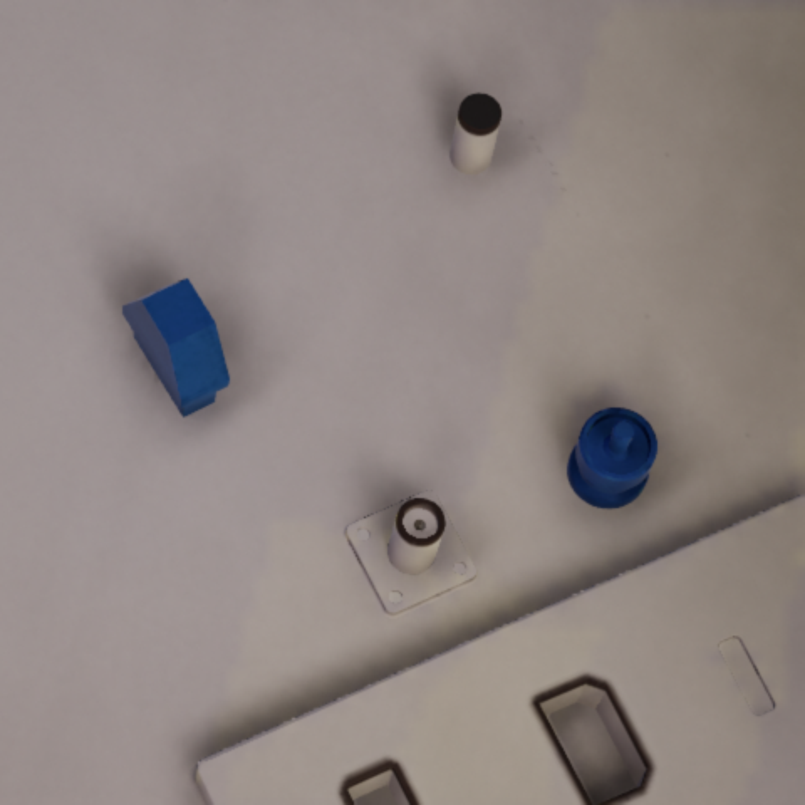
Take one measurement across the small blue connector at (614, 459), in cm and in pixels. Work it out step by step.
Physical size ≈ 1.4 cm
Edges: (576, 441), (648, 475)
Size in pixels = √((648 − 576)² + (475 − 441)²) = 80 px
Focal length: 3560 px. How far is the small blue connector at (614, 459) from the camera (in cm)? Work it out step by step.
Depth = focal length × physical size ÷ size in pixels = 3560 × 1.4 ÷ 80 = 62.3 cm
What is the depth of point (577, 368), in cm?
62.5
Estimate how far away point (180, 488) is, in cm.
61.3
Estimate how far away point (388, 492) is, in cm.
61.5
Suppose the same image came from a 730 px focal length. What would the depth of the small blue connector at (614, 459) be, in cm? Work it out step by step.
Depth = focal length × physical size ÷ size in pixels = 730 × 1.4 ÷ 80 = 12.8 cm
